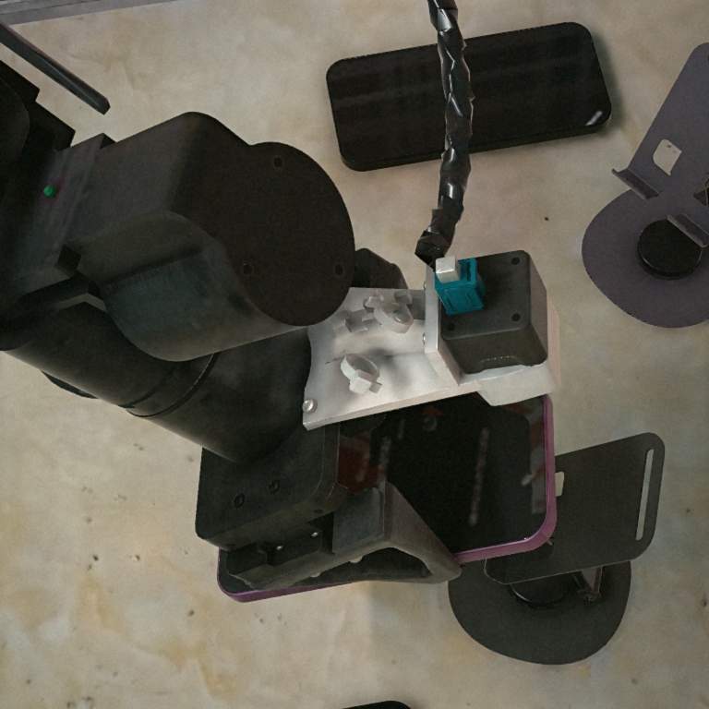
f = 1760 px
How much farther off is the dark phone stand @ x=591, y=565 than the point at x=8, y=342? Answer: 6.1 inches
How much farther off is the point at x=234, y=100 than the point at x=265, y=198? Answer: 17.3 inches
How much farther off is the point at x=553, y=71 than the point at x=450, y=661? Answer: 5.7 inches
